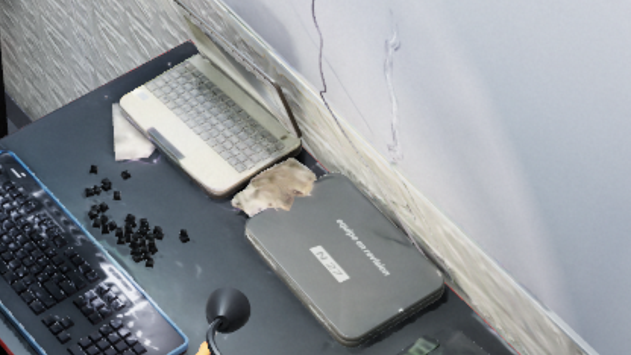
Using depth, how far is the blue rimmed keyboard seen at x=9, y=240 from the netbook seen at x=187, y=119? Reply in plain English. The distance separating the blue rimmed keyboard seen at x=9, y=240 and the netbook seen at x=187, y=119 is roughly 1.2 ft.
Using depth, how far is the white paper seen at x=125, y=149 from pixel x=279, y=12? Reply in plain English. The distance separating the white paper seen at x=125, y=149 and pixel x=279, y=12 is roughly 1.1 ft.
Using depth, how far is pixel x=216, y=245 from pixel x=552, y=2? Reply in plain English. The distance separating pixel x=216, y=245 and pixel x=552, y=2 is roughly 2.5 ft.
Using depth, how far is pixel x=108, y=269 from pixel x=208, y=255? Reply in plain English. The distance separating pixel x=108, y=269 and pixel x=208, y=255 is roughly 0.5 ft.
Using depth, how far is pixel x=18, y=325 from pixel x=31, y=279? Reply in plain English. The distance separating pixel x=18, y=325 and pixel x=31, y=279 is roughly 0.3 ft.
